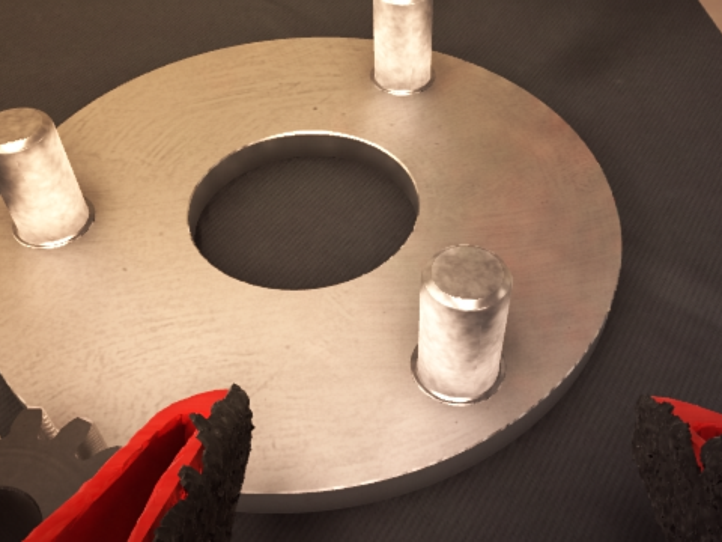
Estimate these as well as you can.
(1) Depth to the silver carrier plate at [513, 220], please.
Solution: 6.5 inches
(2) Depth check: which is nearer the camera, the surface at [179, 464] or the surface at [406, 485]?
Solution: The surface at [179, 464]
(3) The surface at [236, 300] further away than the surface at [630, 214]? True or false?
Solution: False
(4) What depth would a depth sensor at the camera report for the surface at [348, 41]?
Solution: 8.5 inches
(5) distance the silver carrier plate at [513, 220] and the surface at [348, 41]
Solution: 3.2 inches
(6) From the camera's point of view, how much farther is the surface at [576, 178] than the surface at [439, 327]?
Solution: 2.0 inches
